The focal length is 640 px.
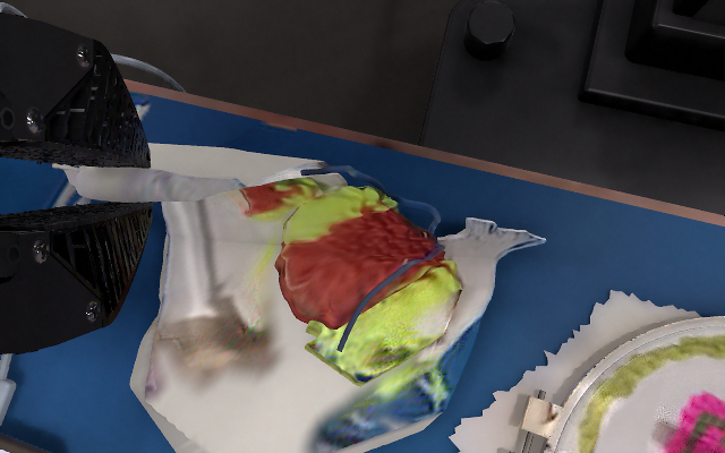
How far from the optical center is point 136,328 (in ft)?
0.942

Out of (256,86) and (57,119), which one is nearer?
(57,119)

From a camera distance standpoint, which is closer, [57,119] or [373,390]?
[57,119]

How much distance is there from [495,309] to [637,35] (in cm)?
51.3

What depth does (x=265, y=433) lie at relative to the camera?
272 mm

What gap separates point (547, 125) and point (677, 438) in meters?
0.535

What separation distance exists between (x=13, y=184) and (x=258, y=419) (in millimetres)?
159

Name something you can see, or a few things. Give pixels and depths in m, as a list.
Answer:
- white cable (165, 79): 0.320 m

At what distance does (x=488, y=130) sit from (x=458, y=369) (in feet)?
1.677

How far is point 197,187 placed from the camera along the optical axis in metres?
0.197

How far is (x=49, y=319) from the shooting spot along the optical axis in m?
0.130

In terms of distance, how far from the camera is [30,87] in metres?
0.124

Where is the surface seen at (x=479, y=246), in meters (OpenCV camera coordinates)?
(0.049, 0.008, 0.267)

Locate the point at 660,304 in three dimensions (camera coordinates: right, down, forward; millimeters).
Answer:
(127, 33, 273)

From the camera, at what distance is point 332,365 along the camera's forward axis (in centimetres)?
27.3

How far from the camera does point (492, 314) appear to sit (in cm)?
27.7

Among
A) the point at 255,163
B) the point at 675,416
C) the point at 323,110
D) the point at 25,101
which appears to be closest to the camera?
the point at 25,101

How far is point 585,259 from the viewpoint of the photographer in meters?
0.278
